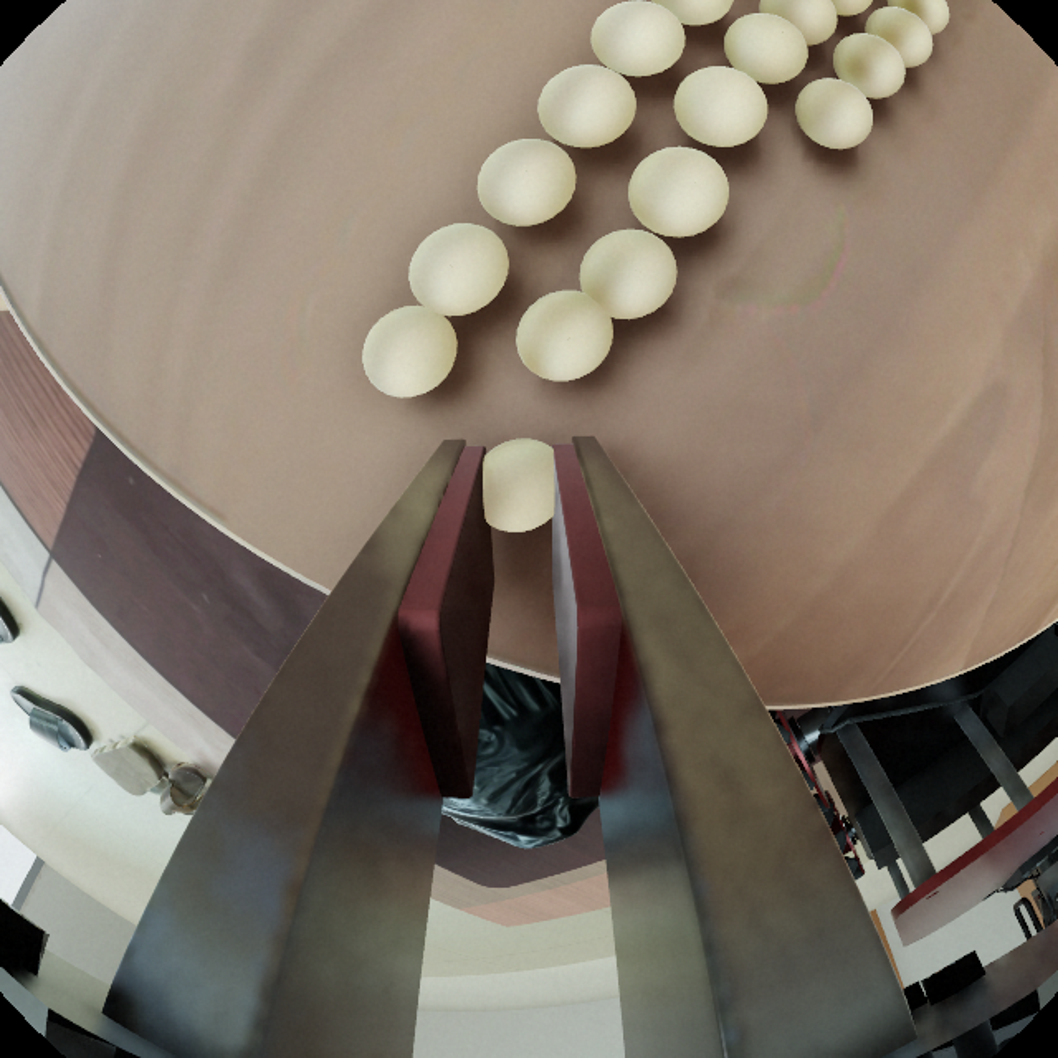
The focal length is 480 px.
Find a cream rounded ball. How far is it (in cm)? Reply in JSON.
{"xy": [516, 475], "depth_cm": 6.2}
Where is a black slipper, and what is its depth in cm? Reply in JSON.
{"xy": [78, 734], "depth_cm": 59.2}
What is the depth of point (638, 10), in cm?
3.7
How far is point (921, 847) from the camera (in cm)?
21.5
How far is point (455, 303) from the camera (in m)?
0.06
